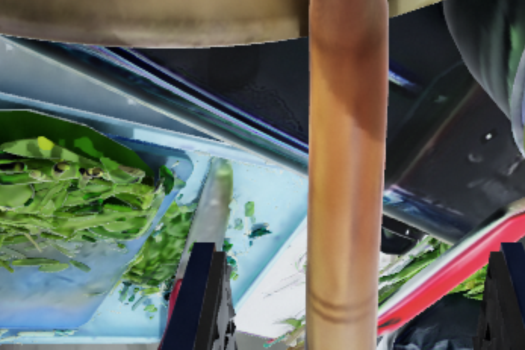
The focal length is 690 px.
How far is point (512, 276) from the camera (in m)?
0.114
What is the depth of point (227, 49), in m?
0.268
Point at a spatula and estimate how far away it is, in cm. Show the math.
Pixel: (341, 91)
Edge pixels: (310, 107), (387, 108)
Apparent size = sqrt((387 - 310)**2 + (108 - 107)**2) = 77 px
Actual size ~ 1.6 cm
Distance = focal length * actual size / apparent size = 690 * 1.6 / 77 = 14.3 cm
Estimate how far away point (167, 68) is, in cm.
26.3
